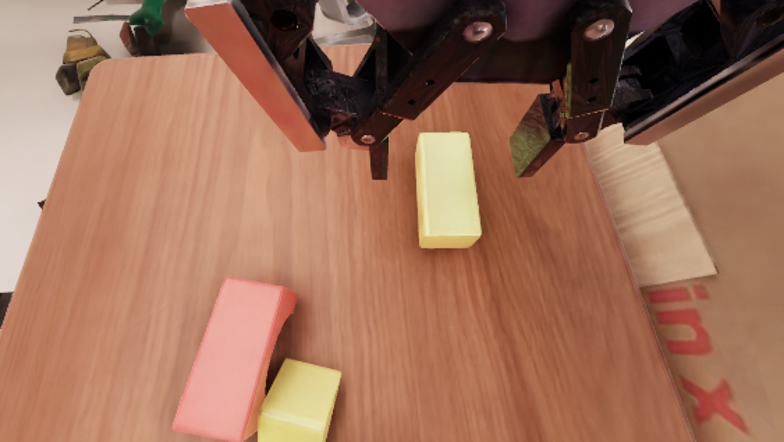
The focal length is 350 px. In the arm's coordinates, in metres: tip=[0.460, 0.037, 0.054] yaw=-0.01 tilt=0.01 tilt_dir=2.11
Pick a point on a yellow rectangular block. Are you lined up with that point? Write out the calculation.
Yellow rectangular block: at (461, 229)
Where the gripper would land: (443, 178)
Gap right in the picture ≈ 0.006 m
Gap up in the picture ≈ -0.028 m
Picture right, in the arm's axes = (cos(yaw), sin(yaw)) = (cos(-0.01), sin(-0.01)) = (1.000, -0.010)
Picture up, in the arm's axes = (-sin(yaw), cos(yaw)) = (0.010, 1.000)
Move = gap right × picture right + gap up × picture up = 0.006 × (1.000, -0.010) + (-0.028) × (0.010, 1.000) = (0.006, -0.028) m
New position = tip + move = (0.460, 0.037) + (0.006, -0.028) = (0.466, 0.009) m
Length of the move = √(0.006² + (-0.028)²) = 0.029 m
Lined up (within 0.02 m)? 0.029 ≥ 0.02, so no
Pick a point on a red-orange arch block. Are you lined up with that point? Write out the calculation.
Red-orange arch block: at (244, 326)
Where the gripper would land: (443, 178)
Gap right in the picture ≈ -0.095 m
Gap up in the picture ≈ -0.069 m
Picture right, in the arm's axes = (cos(yaw), sin(yaw)) = (cos(-0.01), sin(-0.01)) = (1.000, -0.010)
Picture up, in the arm's axes = (-sin(yaw), cos(yaw)) = (0.010, 1.000)
Move = gap right × picture right + gap up × picture up = -0.095 × (1.000, -0.010) + (-0.069) × (0.010, 1.000) = (-0.096, -0.068) m
New position = tip + move = (0.460, 0.037) + (-0.096, -0.068) = (0.364, -0.031) m
Length of the move = √((-0.096)² + (-0.068)²) = 0.118 m
Lined up (within 0.02 m)? 0.118 ≥ 0.02, so no
